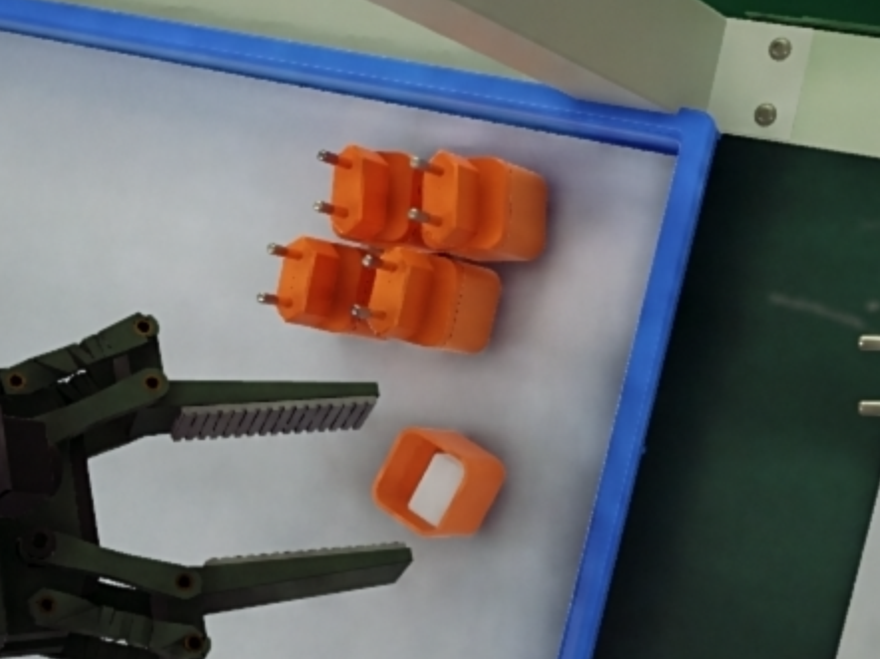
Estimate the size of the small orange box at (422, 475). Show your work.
True size: about 4.3 cm
Opposite edges: (388, 457), (487, 509)
Apparent size = sqrt((487 - 388)^2 + (509 - 457)^2) = 112 px
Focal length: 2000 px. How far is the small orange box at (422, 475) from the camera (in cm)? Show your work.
Depth = focal length * true size / apparent size = 2000 * 4.3 / 112 = 76.8 cm
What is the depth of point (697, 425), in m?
0.725
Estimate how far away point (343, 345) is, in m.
0.779
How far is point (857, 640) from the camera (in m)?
0.694
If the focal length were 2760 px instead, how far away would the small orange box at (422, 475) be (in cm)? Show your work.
Depth = focal length * true size / apparent size = 2760 * 4.3 / 112 = 106.0 cm
